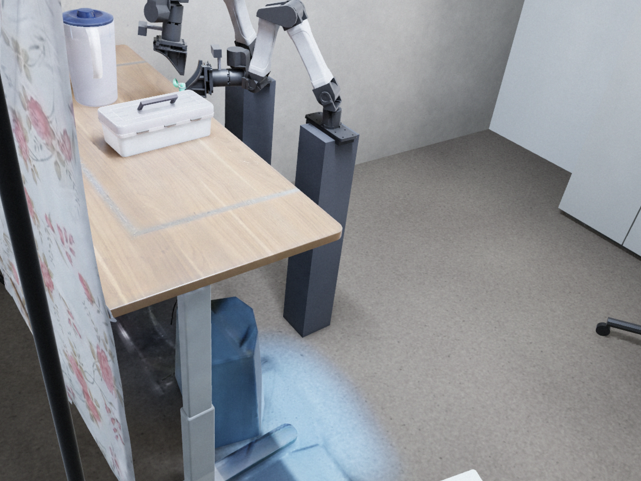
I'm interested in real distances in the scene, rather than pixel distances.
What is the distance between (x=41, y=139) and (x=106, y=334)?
0.817ft

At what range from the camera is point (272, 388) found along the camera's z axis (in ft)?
7.017

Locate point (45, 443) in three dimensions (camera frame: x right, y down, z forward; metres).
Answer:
(-0.878, 0.646, 1.867)

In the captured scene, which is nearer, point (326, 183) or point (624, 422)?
point (326, 183)

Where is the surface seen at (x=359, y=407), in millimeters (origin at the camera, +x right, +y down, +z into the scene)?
(139, 599, 2110)

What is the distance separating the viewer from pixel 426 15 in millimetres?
3279

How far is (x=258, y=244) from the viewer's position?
138.3 centimetres

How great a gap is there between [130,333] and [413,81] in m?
2.206

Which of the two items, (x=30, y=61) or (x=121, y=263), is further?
(x=121, y=263)

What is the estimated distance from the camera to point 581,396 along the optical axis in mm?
2264

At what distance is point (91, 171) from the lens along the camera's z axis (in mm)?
1567

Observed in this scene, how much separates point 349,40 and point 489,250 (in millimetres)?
1299

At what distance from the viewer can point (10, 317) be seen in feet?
7.494

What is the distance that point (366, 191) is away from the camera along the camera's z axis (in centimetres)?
334.0

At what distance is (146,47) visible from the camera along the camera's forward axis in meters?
2.437

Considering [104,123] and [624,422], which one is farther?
[624,422]

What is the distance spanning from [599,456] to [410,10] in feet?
7.720
